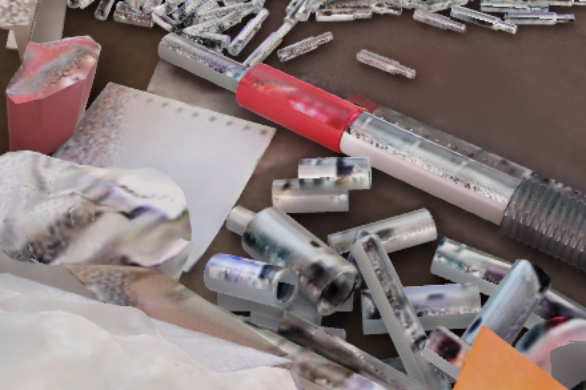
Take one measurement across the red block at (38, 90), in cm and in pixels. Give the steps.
Physical size ≈ 5.1 cm
Opposite edges: (9, 82), (86, 104)
Apparent size = √((86 − 9)² + (104 − 82)²) = 80 px
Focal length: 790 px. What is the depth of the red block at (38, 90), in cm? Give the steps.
Depth = focal length × physical size / apparent size = 790 × 5.1 / 80 = 50.4 cm
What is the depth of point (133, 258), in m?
0.402
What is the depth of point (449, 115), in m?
0.535
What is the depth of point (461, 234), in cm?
47.7
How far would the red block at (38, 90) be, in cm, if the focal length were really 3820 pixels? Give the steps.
Depth = focal length × physical size / apparent size = 3820 × 5.1 / 80 = 243.5 cm
